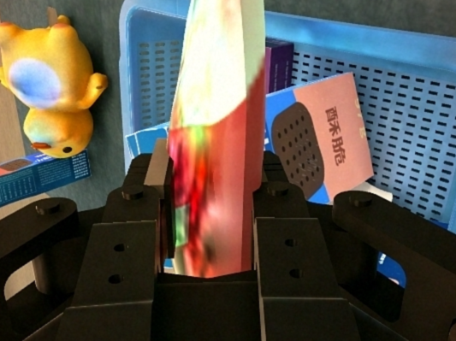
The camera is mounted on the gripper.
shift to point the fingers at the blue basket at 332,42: right: 8 cm, up: 1 cm
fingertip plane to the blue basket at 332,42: 17 cm
